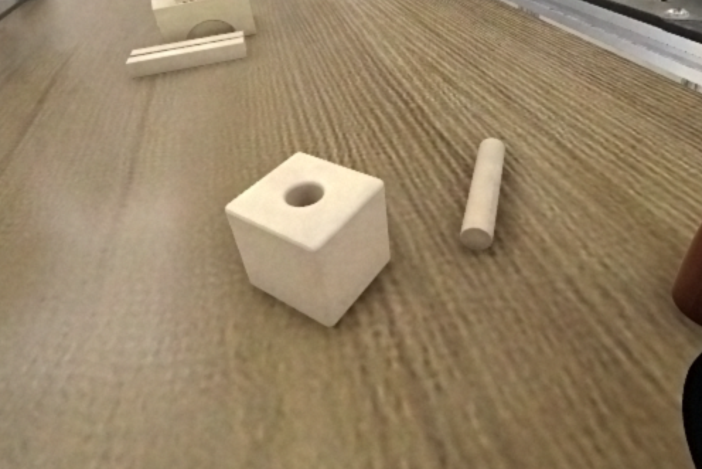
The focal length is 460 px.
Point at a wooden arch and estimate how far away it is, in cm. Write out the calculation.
Location: (180, 20)
Edge pixels: (156, 21), (251, 12)
Size in the image = √((251 − 156)² + (21 − 12)²) = 95 px
Actual size ≈ 6.1 cm
Depth = focal length × actual size / size in the image = 460 × 6.1 / 95 = 29.5 cm
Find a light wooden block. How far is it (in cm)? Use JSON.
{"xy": [324, 245], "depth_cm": 10.0}
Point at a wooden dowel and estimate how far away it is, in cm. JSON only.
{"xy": [476, 225], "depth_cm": 12.6}
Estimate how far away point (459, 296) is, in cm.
11.9
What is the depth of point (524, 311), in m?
0.11
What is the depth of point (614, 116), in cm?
18.0
